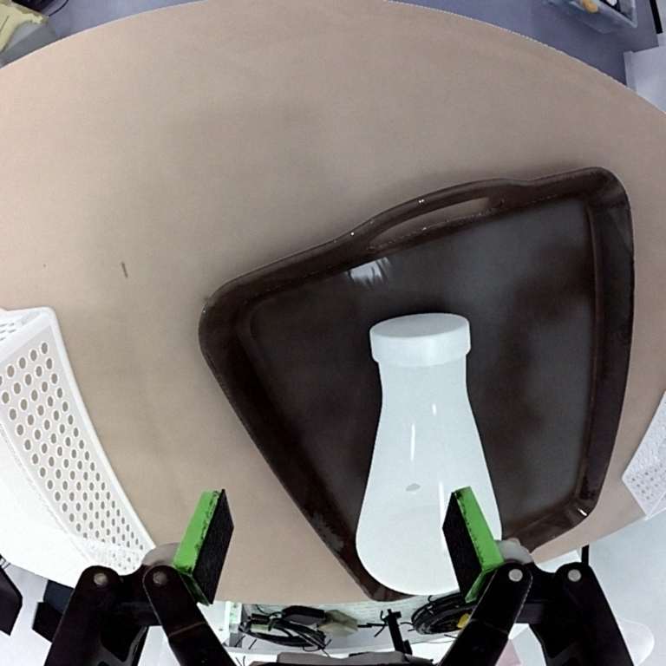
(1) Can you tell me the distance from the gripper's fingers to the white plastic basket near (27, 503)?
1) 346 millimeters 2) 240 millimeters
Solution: 2
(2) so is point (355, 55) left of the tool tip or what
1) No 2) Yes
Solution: 1
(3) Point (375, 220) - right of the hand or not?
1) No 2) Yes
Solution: 2
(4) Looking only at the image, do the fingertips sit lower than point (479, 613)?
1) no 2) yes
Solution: 1
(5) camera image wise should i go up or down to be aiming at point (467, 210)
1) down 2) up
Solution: 2
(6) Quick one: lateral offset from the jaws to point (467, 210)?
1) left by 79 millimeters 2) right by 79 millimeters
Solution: 2
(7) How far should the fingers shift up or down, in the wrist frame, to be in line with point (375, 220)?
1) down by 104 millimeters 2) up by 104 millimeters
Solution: 2
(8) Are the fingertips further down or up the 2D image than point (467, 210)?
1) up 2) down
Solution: 2
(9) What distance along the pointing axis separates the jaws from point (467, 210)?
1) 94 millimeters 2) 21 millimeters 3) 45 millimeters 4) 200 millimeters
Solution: 1
